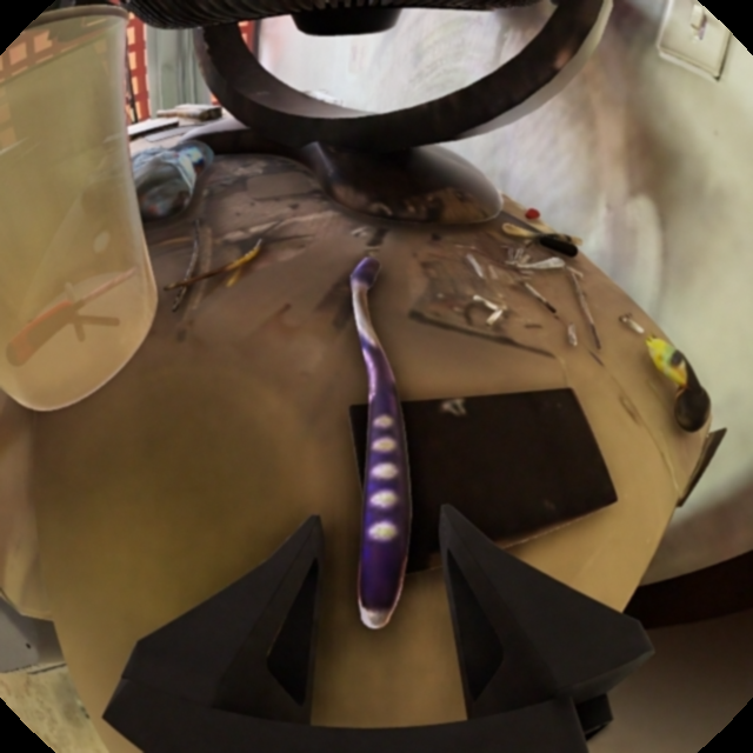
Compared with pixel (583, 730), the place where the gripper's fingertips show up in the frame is higher.
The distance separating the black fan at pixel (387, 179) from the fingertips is 25.0 centimetres.
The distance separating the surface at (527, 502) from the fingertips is 6.4 centimetres.
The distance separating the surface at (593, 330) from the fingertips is 20.2 centimetres.
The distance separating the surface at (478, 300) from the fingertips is 15.2 centimetres.
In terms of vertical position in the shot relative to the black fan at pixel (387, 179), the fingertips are further down.
